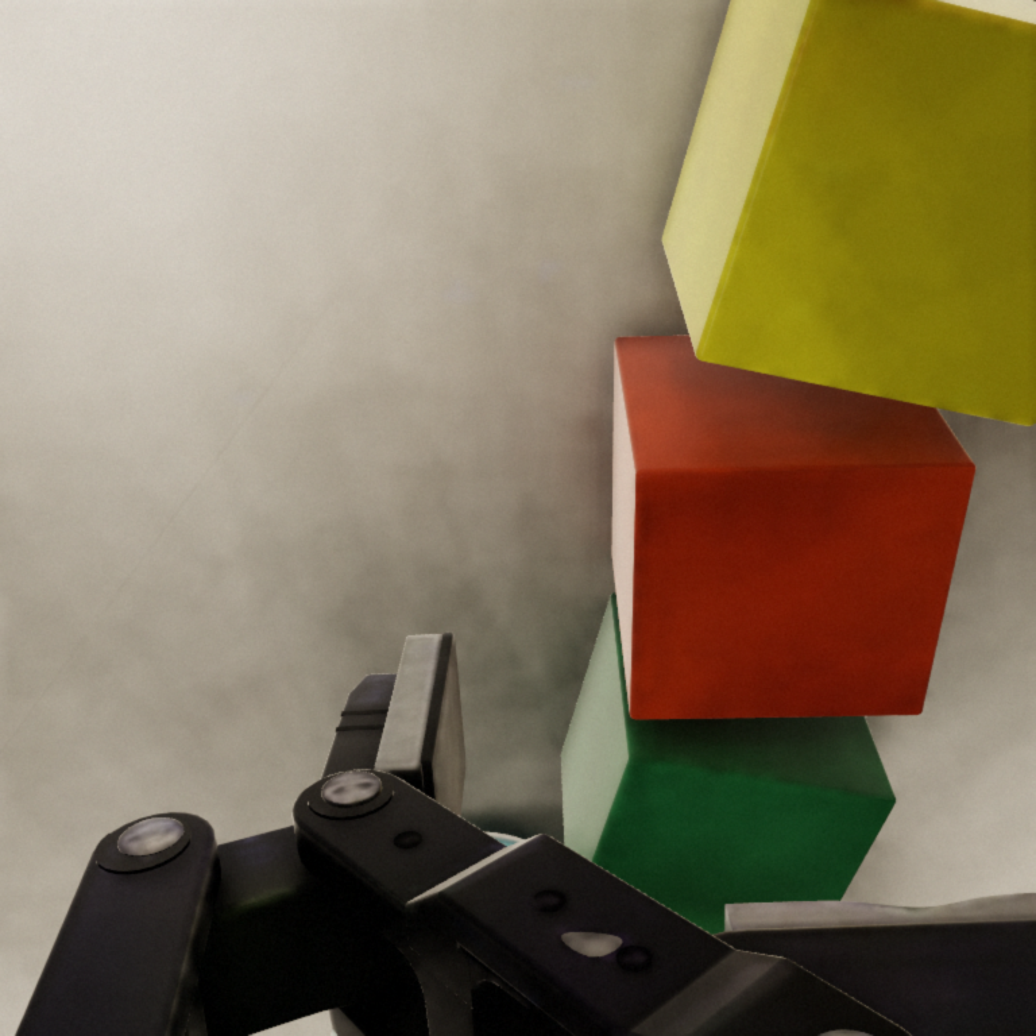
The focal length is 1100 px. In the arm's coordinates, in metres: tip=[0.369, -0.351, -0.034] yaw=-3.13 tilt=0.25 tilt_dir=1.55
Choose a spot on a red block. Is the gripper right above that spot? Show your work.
Red block: at (800, 590)
Where the gripper would land: (739, 612)
Gap right in the picture ≈ 0.009 m
Gap up in the picture ≈ 0.004 m
Picture right, in the arm's axes = (cos(yaw), sin(yaw)) = (cos(-3.13), sin(-3.13)) = (-1.000, -0.012)
Picture up, in the arm's axes = (-sin(yaw), cos(yaw)) = (0.012, -1.000)
Move = gap right × picture right + gap up × picture up = 0.009 × (-1.000, -0.012) + 0.004 × (0.012, -1.000) = (-0.009, -0.004) m
Goal = tip + move = (0.369, -0.351) + (-0.009, -0.004) = (0.360, -0.355) m
Distance to move = √((-0.009)² + (-0.004)²) = 0.010 m
Lined up (within 0.02 m)? 0.010 < 0.02, so yes
